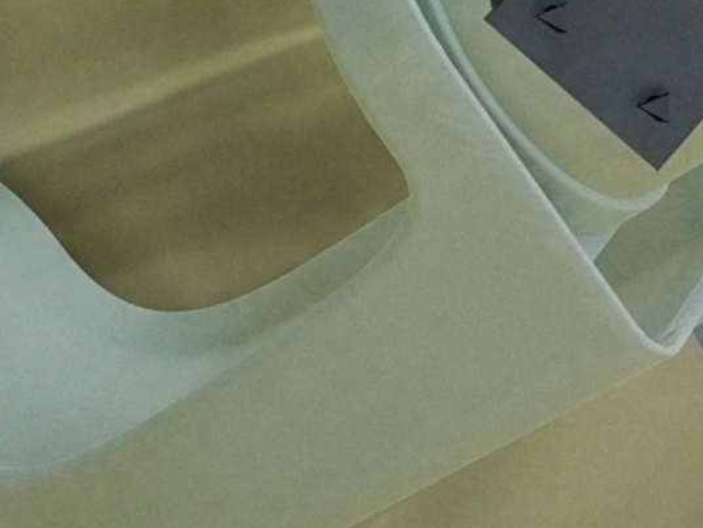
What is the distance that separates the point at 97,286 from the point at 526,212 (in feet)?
0.642

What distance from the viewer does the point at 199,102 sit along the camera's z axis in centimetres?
80.7

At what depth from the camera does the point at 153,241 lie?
0.754 m

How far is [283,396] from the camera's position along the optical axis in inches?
22.46

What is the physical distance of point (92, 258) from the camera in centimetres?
72.9

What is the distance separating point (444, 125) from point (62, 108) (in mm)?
243

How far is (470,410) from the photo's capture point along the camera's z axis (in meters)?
0.555

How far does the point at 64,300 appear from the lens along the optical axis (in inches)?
27.20

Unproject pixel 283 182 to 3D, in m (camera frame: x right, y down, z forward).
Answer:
(-0.021, -0.025, 0.821)

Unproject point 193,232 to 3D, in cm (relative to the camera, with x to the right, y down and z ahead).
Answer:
(-4.6, -0.9, 77.1)

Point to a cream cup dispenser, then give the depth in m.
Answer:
(87,463), 0.597 m

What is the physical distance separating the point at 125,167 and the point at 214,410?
0.195 metres

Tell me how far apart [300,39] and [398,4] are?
0.344 m

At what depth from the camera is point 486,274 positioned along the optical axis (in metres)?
0.541

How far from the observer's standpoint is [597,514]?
0.869m
